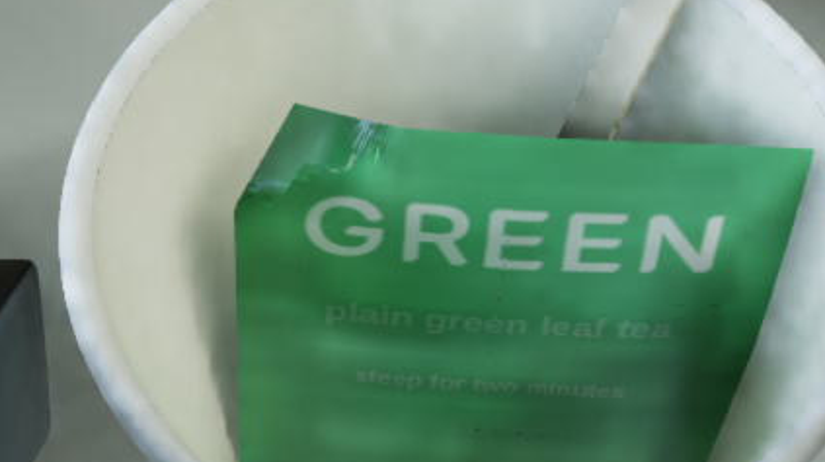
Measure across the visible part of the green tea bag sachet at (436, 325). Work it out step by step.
Physical size: about 6.3 cm
Edge pixels: (236, 308), (750, 353)
Apparent size = sqrt((750 - 236)^2 + (353 - 308)^2) = 516 px
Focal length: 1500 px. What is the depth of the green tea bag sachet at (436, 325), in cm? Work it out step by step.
Depth = focal length * physical size / apparent size = 1500 * 6.3 / 516 = 18.3 cm
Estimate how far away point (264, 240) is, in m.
0.174
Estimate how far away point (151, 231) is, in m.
0.174
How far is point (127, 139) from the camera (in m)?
0.166
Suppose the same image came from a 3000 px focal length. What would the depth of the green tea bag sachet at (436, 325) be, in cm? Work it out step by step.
Depth = focal length * physical size / apparent size = 3000 * 6.3 / 516 = 36.6 cm
